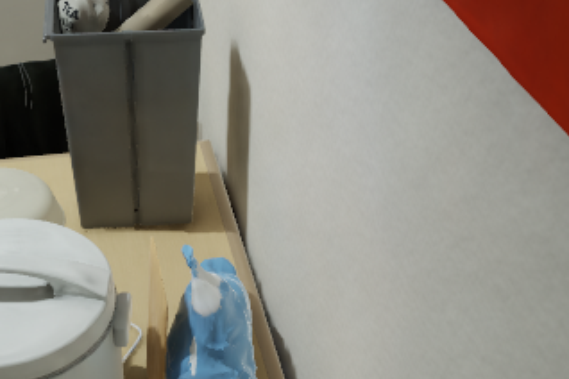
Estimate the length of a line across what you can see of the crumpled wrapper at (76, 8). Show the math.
Actual size ≈ 7.2 cm
Endpoints: (59, 8), (108, 8)
Size in pixels = 108 − 59 = 49 px
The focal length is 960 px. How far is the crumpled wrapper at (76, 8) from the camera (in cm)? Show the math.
Depth = focal length × actual size / size in pixels = 960 × 7.2 / 49 = 141.1 cm
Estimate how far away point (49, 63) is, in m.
1.78
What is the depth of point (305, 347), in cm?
126.5
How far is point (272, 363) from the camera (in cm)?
134.5
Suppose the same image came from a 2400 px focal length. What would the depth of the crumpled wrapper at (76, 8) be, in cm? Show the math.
Depth = focal length × actual size / size in pixels = 2400 × 7.2 / 49 = 352.7 cm
